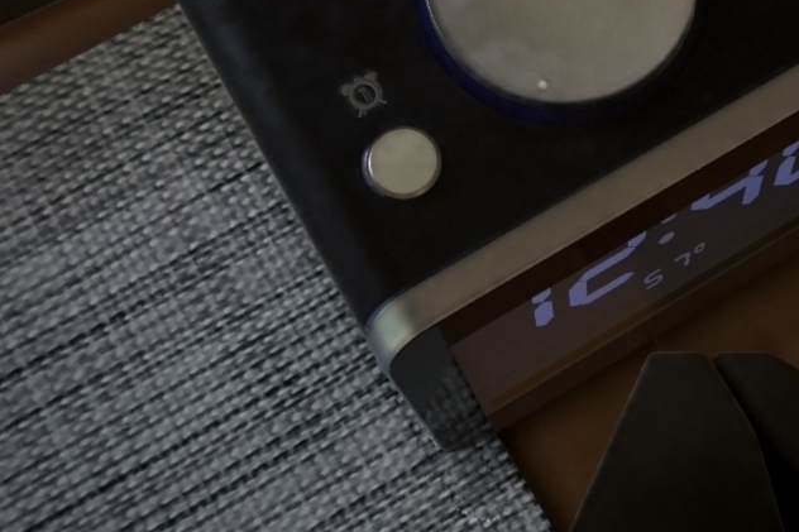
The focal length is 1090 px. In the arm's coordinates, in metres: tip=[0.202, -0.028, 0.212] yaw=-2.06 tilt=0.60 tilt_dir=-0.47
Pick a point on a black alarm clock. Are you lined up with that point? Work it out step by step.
Black alarm clock: at (578, 10)
Going straight down, the gripper lands at: (573, 447)
Offset right in the picture ~ -0.003 m
Offset up in the picture ~ 0.059 m
Picture right, in the arm's axes = (cos(yaw), sin(yaw)) = (cos(-2.06), sin(-2.06)) = (-0.470, -0.883)
Picture up, in the arm's axes = (-sin(yaw), cos(yaw)) = (0.883, -0.470)
Move = offset right * picture right + offset up * picture up = -0.003 * (-0.470, -0.883) + 0.059 * (0.883, -0.470) = (0.054, -0.025) m
Goal = tip + move = (0.202, -0.028) + (0.054, -0.025) = (0.256, -0.053) m
Length of the move = sqrt(0.054**2 + (-0.025)**2) = 0.060 m
Lined up (within 0.02 m)? 0.060 >= 0.02, so no
